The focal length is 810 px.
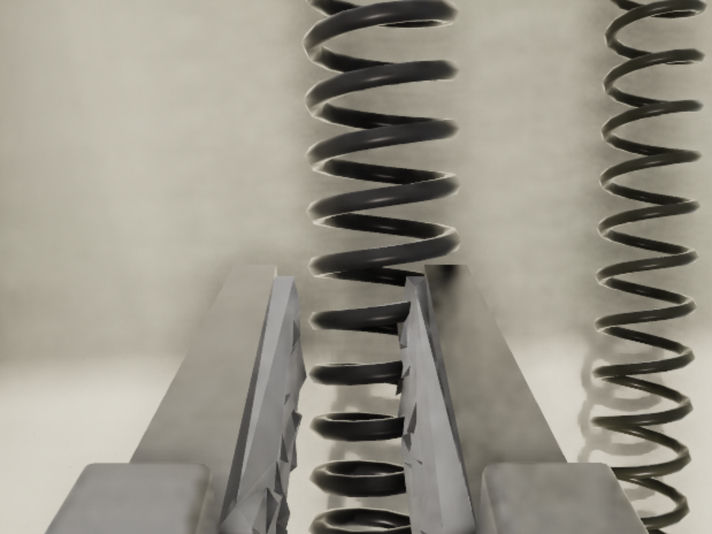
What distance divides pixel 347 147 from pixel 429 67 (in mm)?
11

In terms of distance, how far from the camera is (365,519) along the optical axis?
0.309 ft

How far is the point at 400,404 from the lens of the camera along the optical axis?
0.081 metres

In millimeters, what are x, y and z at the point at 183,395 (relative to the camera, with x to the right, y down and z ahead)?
(-13, 10, 61)

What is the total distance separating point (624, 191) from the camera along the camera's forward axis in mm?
104

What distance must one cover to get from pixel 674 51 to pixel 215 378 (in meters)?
0.066

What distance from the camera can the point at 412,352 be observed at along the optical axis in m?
0.073

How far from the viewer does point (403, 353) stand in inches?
3.11

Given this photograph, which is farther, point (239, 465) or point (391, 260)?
point (391, 260)

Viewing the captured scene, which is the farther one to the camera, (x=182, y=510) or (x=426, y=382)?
(x=426, y=382)

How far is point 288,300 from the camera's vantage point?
0.077 meters

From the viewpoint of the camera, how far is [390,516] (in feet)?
0.311

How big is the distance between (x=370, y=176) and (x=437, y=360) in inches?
1.15

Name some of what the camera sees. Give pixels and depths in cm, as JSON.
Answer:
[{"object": "black spiral binding coil", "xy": [683, 452], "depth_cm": 9.6}]

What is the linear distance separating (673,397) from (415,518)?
4.9cm

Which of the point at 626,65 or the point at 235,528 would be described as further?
the point at 626,65

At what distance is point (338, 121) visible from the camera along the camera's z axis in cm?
9.1

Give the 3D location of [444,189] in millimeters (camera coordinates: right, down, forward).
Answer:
(9, -8, 81)
